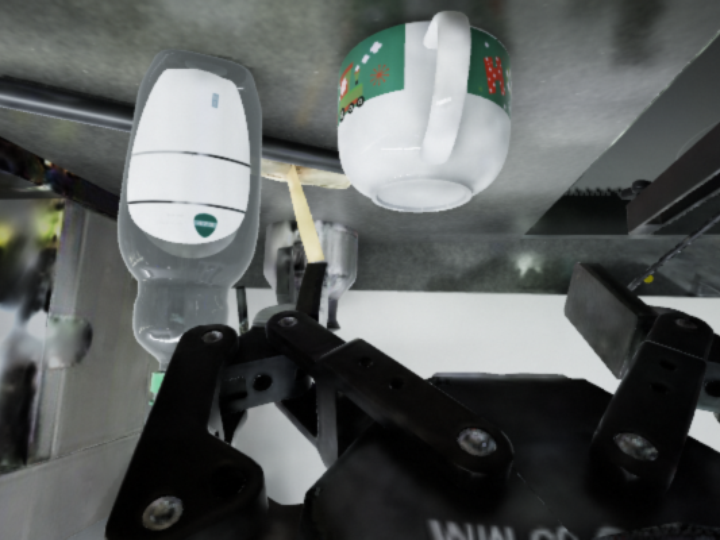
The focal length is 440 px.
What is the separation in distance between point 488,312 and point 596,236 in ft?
0.736

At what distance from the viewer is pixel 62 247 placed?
1.703 feet

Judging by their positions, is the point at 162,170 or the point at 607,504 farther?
the point at 162,170

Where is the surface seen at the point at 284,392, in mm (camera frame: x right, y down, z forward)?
(-20, 32, 117)

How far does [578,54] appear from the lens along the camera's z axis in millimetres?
299

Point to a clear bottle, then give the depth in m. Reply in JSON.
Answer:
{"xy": [218, 193], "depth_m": 0.283}

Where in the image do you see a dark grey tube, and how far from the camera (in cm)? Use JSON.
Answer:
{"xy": [85, 110], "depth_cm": 34.8}

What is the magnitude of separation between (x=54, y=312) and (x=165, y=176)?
1.156 ft

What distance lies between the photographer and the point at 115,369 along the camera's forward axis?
61.6cm

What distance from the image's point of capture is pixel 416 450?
78 millimetres

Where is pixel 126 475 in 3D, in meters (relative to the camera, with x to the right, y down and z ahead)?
(-0.039, 0.034, 0.072)

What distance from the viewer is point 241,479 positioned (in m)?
0.074

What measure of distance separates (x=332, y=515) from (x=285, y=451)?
832 mm

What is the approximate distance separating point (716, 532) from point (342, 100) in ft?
0.968

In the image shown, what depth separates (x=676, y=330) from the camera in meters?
0.113

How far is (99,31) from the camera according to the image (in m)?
0.281

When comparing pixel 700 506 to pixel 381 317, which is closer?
pixel 700 506

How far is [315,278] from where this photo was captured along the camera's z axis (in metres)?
0.144

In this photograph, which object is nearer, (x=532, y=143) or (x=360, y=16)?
(x=360, y=16)
